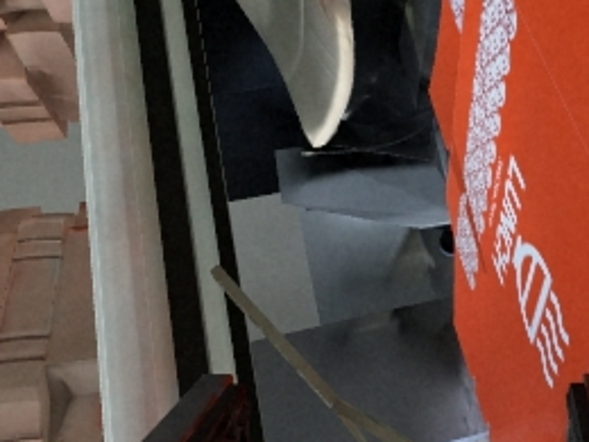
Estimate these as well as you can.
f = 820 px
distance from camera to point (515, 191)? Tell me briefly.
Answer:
Roughly 320 mm from the viewpoint.
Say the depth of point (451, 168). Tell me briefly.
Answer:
About 431 mm.
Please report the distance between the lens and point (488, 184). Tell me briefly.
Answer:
Close to 362 mm.
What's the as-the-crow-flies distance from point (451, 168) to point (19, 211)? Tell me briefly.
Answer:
~634 mm
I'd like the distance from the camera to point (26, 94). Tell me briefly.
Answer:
Roughly 837 mm from the viewpoint.
